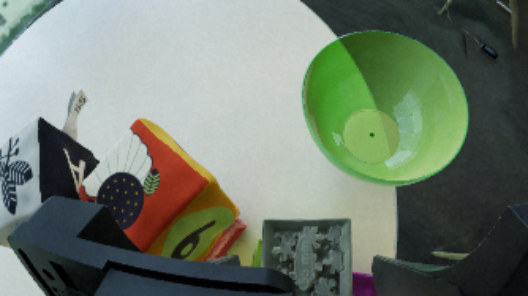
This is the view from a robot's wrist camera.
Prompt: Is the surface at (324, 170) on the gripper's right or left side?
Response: Looks like right.

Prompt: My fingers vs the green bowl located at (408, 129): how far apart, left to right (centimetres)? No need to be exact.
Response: It's 11 cm to the right.

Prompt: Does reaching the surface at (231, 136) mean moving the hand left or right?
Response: My answer: left.

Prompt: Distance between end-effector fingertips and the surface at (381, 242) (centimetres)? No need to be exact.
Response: About 14 cm from the surface at (381, 242).

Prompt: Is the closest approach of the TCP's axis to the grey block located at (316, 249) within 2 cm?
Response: Yes

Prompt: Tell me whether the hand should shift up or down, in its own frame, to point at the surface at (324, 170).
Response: In the gripper's own frame, pointing straight at the surface at (324, 170) requires the gripper to move down.

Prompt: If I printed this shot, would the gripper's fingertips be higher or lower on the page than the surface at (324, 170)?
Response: In the shot, the gripper's fingertips appear lower than the surface at (324, 170).

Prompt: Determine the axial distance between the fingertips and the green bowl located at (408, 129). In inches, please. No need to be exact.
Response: Approximately 7 in.

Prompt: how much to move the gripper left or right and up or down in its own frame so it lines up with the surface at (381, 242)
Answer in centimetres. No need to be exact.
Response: It's 7 cm to the right and 8 cm down in the gripper's frame.

